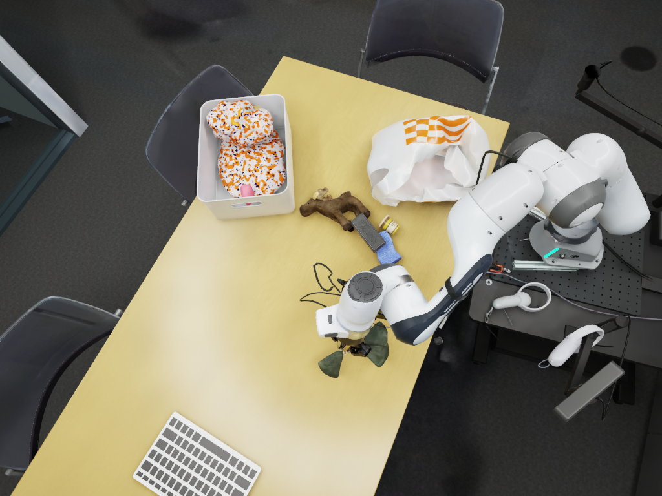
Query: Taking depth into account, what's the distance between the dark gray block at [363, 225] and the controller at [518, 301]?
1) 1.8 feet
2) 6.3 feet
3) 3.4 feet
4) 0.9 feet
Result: 1) 1.8 feet
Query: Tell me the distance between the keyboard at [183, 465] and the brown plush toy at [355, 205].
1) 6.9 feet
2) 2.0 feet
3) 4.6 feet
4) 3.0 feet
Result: 4) 3.0 feet
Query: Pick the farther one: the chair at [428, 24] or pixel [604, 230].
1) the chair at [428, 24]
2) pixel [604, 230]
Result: 1) the chair at [428, 24]
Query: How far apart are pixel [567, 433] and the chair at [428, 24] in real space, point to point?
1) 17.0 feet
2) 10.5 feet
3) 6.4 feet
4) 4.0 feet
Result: 3) 6.4 feet
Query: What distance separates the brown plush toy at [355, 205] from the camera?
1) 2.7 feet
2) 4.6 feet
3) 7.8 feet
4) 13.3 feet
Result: 2) 4.6 feet
